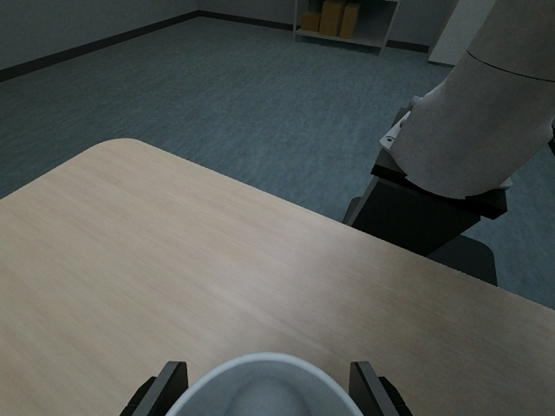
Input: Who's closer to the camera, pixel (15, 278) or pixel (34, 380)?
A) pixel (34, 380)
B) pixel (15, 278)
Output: A
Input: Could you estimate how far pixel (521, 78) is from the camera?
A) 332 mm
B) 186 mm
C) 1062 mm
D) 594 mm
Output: B
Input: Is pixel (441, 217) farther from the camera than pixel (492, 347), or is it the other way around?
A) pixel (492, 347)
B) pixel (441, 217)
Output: B
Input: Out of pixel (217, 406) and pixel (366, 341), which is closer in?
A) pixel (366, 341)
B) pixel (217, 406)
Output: B
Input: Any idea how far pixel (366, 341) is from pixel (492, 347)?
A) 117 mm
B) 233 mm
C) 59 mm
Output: A
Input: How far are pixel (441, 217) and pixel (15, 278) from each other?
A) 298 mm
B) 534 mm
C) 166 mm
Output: B
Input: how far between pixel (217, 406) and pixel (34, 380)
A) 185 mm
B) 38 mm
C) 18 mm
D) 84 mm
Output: A
